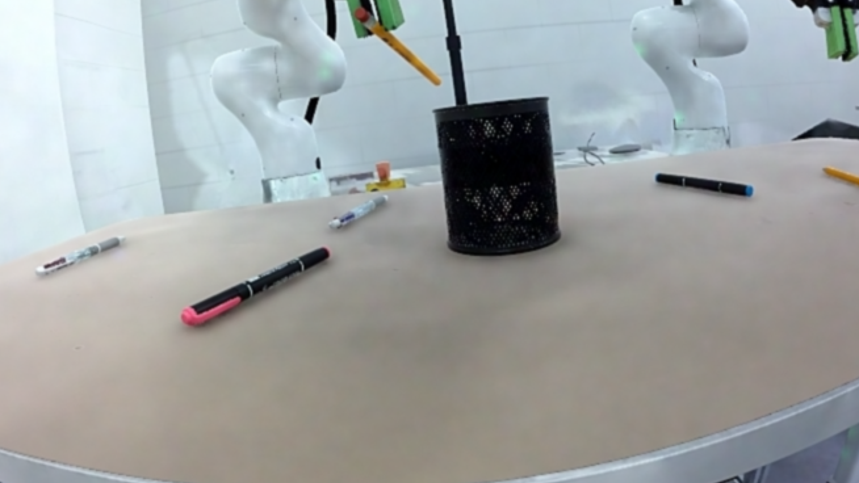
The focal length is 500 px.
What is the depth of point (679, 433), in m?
0.109
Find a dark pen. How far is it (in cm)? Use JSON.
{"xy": [728, 189], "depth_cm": 36.2}
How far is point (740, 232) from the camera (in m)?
0.264
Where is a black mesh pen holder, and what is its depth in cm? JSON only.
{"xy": [511, 151], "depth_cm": 30.3}
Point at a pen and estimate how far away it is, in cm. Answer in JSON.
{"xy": [42, 271], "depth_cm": 38.9}
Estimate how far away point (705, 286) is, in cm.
20.1
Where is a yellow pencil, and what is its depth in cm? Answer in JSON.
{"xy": [364, 15], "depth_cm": 26.6}
